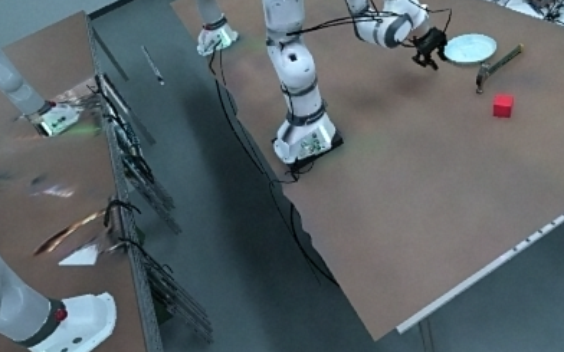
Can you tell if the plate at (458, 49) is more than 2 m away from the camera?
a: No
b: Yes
a
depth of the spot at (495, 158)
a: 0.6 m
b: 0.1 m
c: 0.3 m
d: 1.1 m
d
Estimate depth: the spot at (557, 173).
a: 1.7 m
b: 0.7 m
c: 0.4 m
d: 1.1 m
d
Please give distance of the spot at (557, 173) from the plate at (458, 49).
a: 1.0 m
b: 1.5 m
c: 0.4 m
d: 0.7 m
d
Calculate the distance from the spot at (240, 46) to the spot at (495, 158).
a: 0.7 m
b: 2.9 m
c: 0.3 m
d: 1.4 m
d
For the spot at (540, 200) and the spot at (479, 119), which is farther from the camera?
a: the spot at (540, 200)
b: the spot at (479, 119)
b
